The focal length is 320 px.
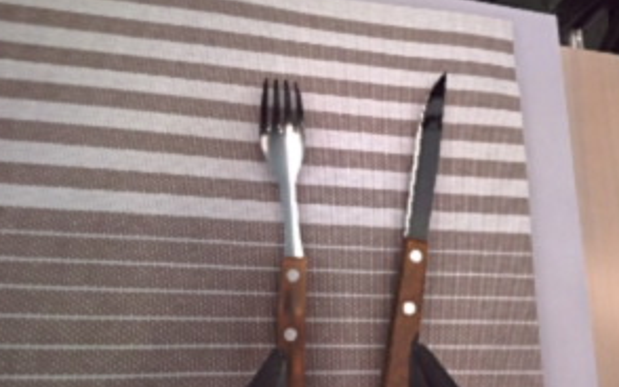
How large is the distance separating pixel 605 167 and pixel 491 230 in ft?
0.427

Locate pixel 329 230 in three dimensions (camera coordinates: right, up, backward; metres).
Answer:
(0.013, -0.022, -0.174)

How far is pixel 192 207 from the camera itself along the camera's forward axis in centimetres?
17.4

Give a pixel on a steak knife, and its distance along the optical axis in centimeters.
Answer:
(396, 375), 14.5 centimeters

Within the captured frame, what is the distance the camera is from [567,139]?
0.202m

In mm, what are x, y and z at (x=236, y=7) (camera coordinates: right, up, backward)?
(-40, 109, -209)

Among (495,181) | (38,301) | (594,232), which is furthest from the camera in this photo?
(594,232)

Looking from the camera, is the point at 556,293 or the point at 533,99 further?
the point at 533,99

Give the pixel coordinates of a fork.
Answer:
(293, 306)

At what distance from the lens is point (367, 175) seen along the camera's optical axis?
0.184 metres

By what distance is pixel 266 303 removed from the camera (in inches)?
6.37

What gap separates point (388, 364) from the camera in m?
0.147

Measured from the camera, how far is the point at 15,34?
0.196 m

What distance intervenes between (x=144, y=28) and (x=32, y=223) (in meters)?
0.120

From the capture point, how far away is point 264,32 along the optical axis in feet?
0.674

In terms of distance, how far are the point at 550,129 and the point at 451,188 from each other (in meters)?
0.088

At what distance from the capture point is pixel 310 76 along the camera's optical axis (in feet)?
0.655

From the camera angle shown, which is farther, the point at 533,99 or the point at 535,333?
the point at 533,99

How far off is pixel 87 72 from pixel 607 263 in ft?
1.137
